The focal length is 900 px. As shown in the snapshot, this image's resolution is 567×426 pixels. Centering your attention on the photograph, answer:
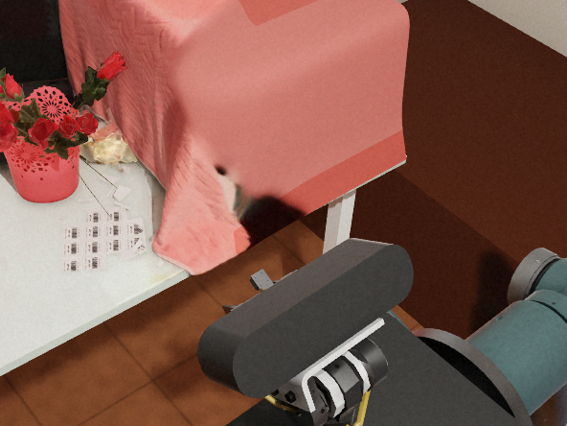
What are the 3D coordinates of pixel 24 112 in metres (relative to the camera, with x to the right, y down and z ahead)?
(-0.487, -0.188, 1.687)

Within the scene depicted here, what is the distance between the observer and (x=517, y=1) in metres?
2.887

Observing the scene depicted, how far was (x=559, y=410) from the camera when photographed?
3.640 feet

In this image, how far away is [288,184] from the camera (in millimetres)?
1691

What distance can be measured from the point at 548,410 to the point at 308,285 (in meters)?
0.638

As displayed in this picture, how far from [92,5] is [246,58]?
1.169 ft

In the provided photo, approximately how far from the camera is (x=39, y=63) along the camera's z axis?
1.935 metres

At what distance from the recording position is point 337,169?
1760 millimetres

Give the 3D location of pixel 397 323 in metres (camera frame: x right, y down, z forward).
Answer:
(0.101, 0.098, 0.797)

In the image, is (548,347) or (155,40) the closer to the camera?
(548,347)

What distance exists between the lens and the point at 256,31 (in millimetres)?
1607

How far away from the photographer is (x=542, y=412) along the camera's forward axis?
110.5 cm

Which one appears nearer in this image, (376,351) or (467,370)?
(376,351)

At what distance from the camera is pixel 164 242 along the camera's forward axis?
163.0 cm

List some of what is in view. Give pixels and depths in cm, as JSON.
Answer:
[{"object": "white barcode label sheet", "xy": [94, 235], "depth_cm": 166.5}, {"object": "red artificial flower", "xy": [102, 81], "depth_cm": 163.7}]

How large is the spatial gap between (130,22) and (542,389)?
106.8 centimetres

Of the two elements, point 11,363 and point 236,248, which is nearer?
point 11,363

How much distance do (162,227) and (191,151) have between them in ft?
0.510
